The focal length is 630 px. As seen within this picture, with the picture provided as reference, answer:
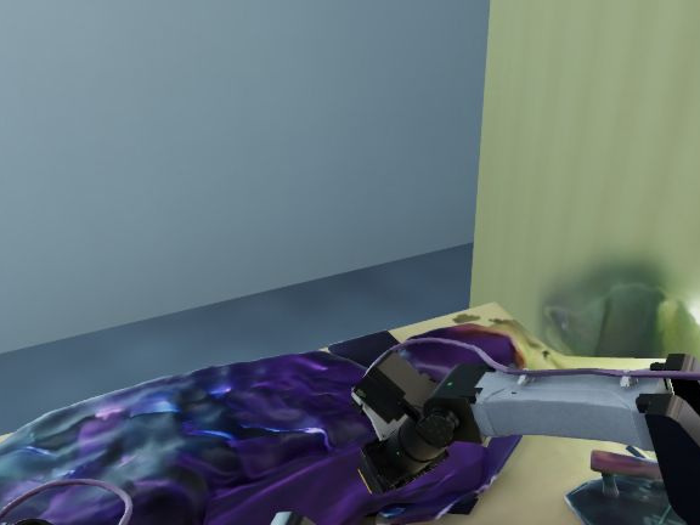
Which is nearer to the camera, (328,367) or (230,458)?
(230,458)

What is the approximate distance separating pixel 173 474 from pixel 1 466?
0.893 ft

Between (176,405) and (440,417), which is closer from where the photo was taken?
(440,417)

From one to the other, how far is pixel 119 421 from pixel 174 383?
10.6 cm

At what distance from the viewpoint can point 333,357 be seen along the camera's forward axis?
3.824ft

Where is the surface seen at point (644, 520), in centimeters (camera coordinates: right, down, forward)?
(41.0, 36.0, 87.0)

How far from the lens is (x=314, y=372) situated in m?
1.11

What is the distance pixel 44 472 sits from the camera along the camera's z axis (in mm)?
937

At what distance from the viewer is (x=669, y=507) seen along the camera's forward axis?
0.88m

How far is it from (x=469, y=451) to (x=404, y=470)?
23.5 cm

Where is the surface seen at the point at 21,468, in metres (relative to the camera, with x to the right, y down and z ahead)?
(-0.481, 0.302, 0.940)

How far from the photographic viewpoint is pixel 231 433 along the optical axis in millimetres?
982

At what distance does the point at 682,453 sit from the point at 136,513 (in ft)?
2.28

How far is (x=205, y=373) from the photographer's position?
43.27 inches

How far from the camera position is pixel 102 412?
1022mm

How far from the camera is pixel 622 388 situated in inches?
22.09

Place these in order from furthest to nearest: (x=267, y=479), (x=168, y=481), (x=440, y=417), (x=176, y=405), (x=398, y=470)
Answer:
(x=176, y=405), (x=267, y=479), (x=168, y=481), (x=398, y=470), (x=440, y=417)

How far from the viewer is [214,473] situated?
3.021ft

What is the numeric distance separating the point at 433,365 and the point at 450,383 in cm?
47.0

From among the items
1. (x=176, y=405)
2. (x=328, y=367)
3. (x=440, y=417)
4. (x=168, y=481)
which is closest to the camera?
(x=440, y=417)

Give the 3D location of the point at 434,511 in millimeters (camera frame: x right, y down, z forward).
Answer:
(124, 365, 925)

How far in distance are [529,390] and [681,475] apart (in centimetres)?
14.8

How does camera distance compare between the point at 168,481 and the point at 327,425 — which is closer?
the point at 168,481
